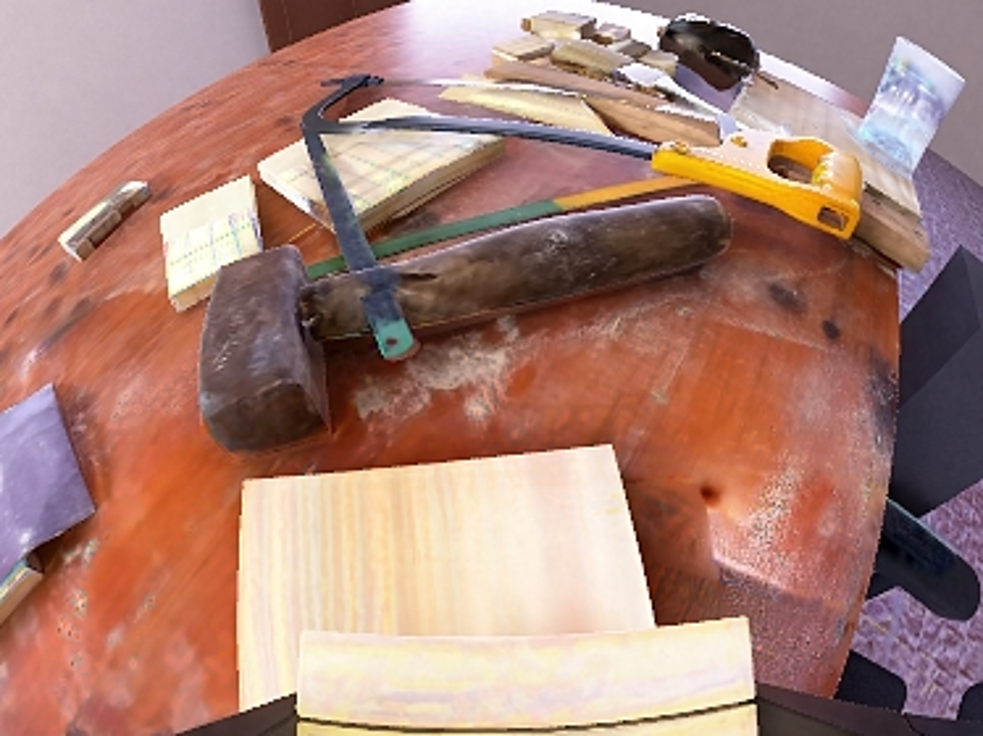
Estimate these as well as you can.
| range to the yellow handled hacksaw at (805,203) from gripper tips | 0.286 m |
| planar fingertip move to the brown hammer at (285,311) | 0.082 m to the left and 0.100 m up |
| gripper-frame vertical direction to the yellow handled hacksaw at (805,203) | up |
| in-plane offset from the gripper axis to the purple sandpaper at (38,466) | 0.228 m to the left and 0.036 m up |
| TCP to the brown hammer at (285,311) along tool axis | 0.099 m |
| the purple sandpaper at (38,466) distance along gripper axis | 0.100 m |
